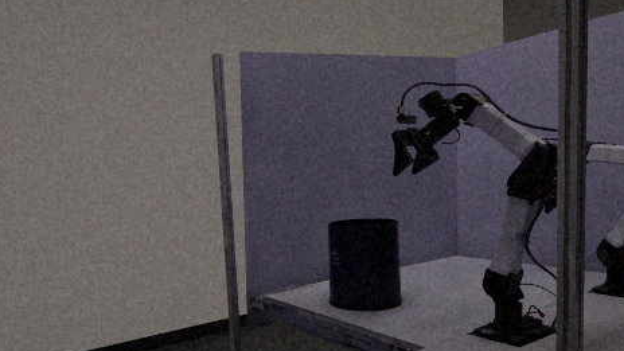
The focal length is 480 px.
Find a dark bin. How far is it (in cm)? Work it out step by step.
Position in the image: (359, 272)
Edges: (329, 266), (399, 264)
Span in pixels = sqrt((399 - 329)**2 + (266 - 264)**2) = 70 px
Real span ~ 21.3 cm
Depth = focal length * real span / span in pixels = 480 * 21.3 / 70 = 146.1 cm
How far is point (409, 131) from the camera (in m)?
1.335
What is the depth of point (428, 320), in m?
1.336
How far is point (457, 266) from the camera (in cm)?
203.2
